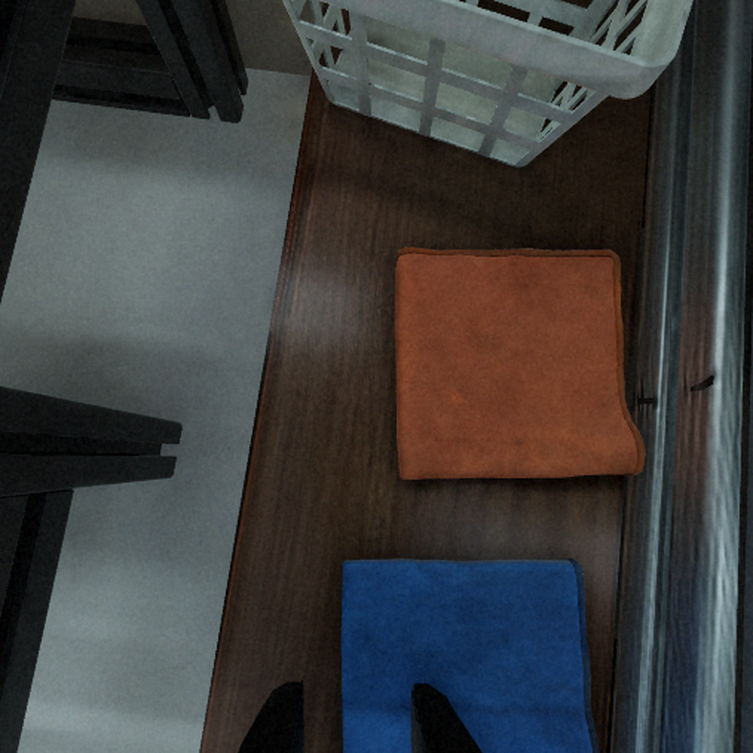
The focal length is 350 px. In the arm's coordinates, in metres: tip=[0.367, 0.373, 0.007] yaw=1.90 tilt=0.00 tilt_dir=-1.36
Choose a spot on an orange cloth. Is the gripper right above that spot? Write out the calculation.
Orange cloth: pixel (510, 401)
Going straight down, the gripper lands at: (359, 701)
Gap right in the picture ≈ 0.067 m
Gap up in the picture ≈ 0.122 m
Picture right, in the arm's axes = (cos(yaw), sin(yaw)) = (cos(1.90), sin(1.90)) = (-0.323, 0.946)
Picture up, in the arm's axes = (-sin(yaw), cos(yaw)) = (-0.946, -0.323)
Move = gap right · picture right + gap up · picture up = 0.067 · (-0.323, 0.946) + 0.122 · (-0.946, -0.323) = (-0.137, 0.024) m
New position = tip + move = (0.367, 0.373) + (-0.137, 0.024) = (0.230, 0.397) m
Distance to move = √((-0.137)² + 0.024²) = 0.139 m
Lined up (within 0.02 m)? 0.139 ≥ 0.02, so no
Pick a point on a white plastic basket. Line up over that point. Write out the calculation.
White plastic basket: pixel (421, 88)
Going straight down, the gripper lands at: (359, 701)
Gap right in the picture ≈ 0.032 m
Gap up in the picture ≈ 0.281 m
Picture right, in the arm's axes = (cos(yaw), sin(yaw)) = (cos(1.90), sin(1.90)) = (-0.323, 0.946)
Picture up, in the arm's axes = (-sin(yaw), cos(yaw)) = (-0.946, -0.323)
Move = gap right · picture right + gap up · picture up = 0.032 · (-0.323, 0.946) + 0.281 · (-0.946, -0.323) = (-0.276, -0.060) m
New position = tip + move = (0.367, 0.373) + (-0.276, -0.060) = (0.091, 0.313) m
Distance to move = √((-0.276)² + (-0.060)²) = 0.282 m
Lined up to begin with (within 0.02 m)? 0.282 ≥ 0.02, so no
